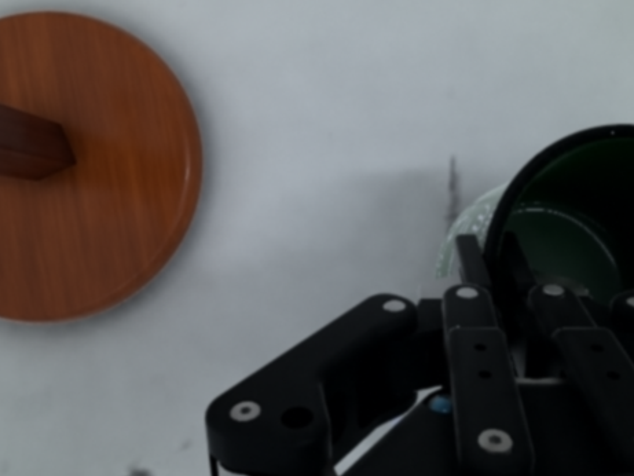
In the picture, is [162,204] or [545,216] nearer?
[545,216]

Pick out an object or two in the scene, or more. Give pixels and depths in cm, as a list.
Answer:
- brown wooden mug tree (54, 200): 31.0 cm

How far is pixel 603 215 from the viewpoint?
25.7cm

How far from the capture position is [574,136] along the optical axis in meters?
0.188

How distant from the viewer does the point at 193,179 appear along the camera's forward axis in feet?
1.008

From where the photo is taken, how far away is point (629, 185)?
0.748 ft

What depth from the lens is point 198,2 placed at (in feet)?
1.053

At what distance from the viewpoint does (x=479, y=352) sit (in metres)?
0.131

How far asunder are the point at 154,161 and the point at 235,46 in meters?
0.070

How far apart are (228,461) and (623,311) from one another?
9.3 centimetres

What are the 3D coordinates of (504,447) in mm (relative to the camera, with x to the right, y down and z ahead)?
(30, 33, 107)

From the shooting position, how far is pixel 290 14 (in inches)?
12.52

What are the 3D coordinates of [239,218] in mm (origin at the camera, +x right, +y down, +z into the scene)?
(-37, -11, 323)

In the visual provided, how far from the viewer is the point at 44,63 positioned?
308 mm

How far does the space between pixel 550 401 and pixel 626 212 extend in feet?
0.482

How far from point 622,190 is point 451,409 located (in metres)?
0.147

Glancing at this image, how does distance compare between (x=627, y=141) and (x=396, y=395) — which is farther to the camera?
(x=627, y=141)

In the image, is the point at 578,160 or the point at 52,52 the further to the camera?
the point at 52,52
